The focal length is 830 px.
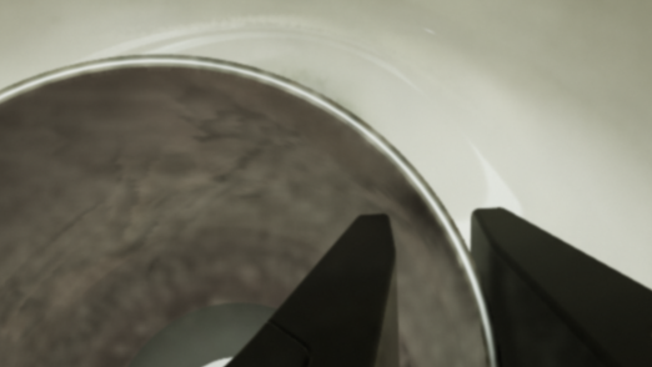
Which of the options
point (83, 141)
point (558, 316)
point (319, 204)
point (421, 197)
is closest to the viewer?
point (558, 316)

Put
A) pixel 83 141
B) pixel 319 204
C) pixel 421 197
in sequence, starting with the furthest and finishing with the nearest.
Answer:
pixel 319 204 > pixel 83 141 > pixel 421 197

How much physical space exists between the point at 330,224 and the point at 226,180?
0.066 ft

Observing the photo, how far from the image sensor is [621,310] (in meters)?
0.07

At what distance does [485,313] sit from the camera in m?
0.09

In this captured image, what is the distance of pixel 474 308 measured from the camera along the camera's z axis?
91 mm

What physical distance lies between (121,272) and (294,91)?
91 millimetres

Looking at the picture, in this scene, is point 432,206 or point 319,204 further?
point 319,204

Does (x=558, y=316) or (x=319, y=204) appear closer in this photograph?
(x=558, y=316)

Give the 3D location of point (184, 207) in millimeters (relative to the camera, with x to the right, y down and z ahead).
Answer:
(-27, 5, 157)

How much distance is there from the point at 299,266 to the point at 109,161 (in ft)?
0.21

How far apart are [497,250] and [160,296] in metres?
0.11

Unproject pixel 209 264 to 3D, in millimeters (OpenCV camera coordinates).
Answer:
(-26, 18, 183)

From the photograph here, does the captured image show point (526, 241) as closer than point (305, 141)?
Yes

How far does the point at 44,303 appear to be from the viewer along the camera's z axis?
0.16 m

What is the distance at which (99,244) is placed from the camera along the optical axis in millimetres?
156

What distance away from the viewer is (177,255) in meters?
0.18

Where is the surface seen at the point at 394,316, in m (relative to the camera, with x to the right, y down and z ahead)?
(0.007, 0.014, 0.089)

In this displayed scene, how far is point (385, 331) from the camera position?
0.08m

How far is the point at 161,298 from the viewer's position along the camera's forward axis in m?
0.18

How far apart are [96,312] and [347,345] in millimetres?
119

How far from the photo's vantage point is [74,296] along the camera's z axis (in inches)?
6.56
